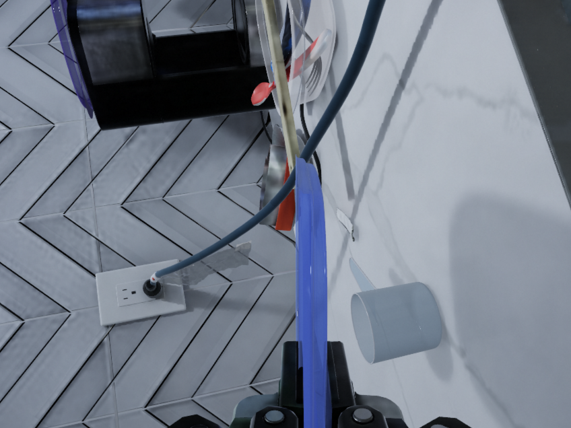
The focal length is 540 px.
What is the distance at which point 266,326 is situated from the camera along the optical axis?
81.4 centimetres

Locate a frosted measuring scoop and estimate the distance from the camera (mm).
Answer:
(407, 305), 348 mm

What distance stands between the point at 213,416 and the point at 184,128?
444mm

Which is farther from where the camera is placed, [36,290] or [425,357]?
[36,290]

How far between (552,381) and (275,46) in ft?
1.178

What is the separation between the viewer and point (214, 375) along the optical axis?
787 mm

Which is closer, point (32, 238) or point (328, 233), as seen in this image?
point (328, 233)

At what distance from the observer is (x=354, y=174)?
48.9 centimetres

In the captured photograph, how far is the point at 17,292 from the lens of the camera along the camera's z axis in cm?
78.9

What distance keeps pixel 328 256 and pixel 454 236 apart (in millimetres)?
338

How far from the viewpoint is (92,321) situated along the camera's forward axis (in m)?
0.790

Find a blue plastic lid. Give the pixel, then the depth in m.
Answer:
(307, 332), 0.160 m

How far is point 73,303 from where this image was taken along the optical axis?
793mm

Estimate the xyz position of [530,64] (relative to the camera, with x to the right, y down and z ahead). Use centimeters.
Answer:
(10.4, -6.3, 22.8)

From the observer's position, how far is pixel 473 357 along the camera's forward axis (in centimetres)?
31.7

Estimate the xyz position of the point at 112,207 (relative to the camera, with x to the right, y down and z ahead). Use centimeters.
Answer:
(-26.5, -1.0, 83.8)

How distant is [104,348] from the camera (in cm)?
78.1

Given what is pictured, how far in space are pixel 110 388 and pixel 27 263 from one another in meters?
0.219

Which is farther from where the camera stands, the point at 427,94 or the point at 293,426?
the point at 427,94
